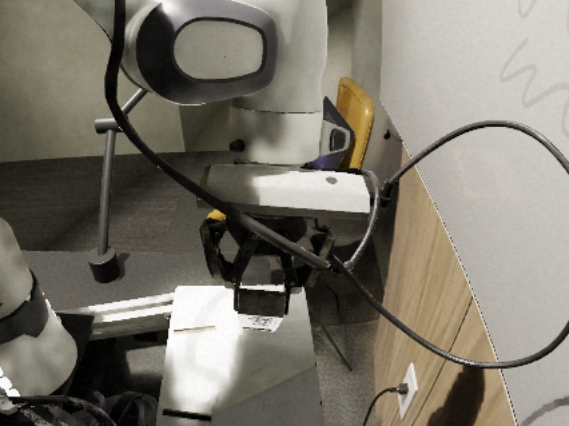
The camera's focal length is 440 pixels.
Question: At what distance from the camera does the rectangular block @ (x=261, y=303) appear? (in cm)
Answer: It's roughly 45.4 cm from the lens.

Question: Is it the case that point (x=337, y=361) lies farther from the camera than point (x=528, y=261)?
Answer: Yes

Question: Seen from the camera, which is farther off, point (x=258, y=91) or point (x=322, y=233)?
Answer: Point (x=322, y=233) is more distant.

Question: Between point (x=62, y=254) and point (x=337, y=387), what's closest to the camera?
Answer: That would be point (x=62, y=254).

